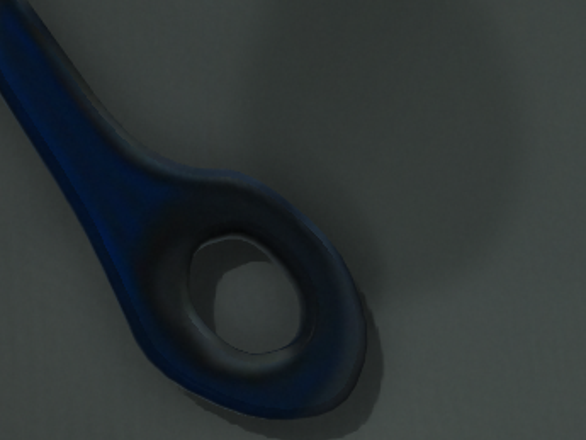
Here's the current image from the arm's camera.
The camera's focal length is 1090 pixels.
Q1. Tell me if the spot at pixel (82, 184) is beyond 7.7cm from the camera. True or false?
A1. true

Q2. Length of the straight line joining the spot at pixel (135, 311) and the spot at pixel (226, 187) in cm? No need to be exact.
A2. About 3cm, straight-line.

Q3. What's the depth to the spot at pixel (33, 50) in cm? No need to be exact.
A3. Maybe 19cm.

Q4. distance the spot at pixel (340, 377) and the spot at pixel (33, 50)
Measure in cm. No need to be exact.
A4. Roughly 8cm.

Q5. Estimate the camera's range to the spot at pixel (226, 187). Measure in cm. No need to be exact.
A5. Its depth is about 19cm.

